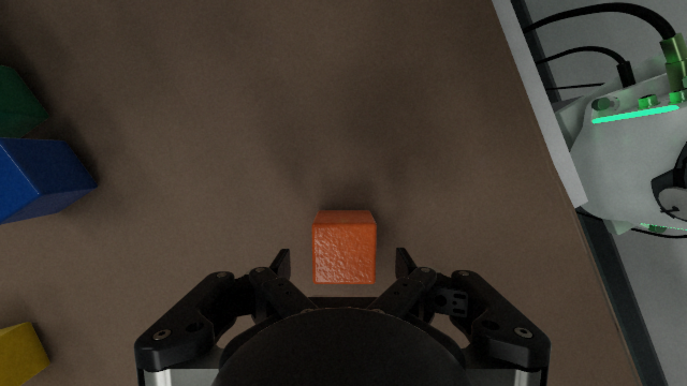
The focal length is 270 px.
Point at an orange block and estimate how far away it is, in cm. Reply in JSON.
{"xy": [335, 255], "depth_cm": 20.6}
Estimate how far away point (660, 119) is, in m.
0.264
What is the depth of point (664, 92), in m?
0.327
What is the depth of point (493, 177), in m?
0.247
